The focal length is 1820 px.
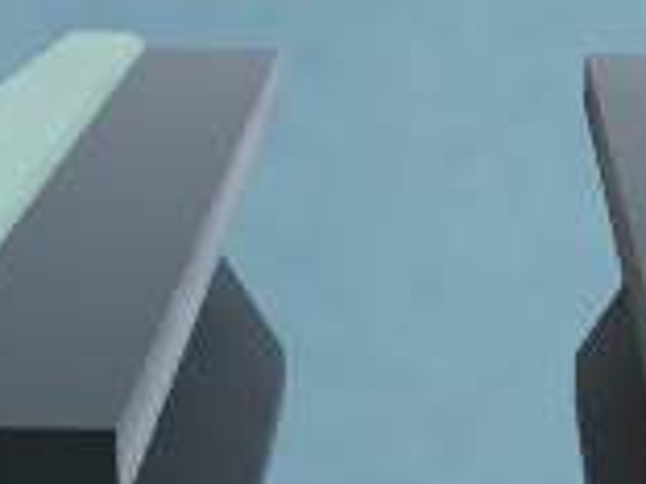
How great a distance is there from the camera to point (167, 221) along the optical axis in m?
0.074

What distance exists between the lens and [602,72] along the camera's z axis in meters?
0.097

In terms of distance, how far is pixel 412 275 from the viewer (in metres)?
0.241

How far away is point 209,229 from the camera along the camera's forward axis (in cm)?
7.6

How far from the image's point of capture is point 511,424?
242mm

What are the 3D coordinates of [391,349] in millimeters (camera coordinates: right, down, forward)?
(9, 14, 243)

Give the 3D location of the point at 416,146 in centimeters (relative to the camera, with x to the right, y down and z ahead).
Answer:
(1.2, -1.2, 23.8)

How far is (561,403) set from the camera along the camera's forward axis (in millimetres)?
241

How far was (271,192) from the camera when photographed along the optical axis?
242mm

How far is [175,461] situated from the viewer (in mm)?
85

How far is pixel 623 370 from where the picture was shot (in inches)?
3.80
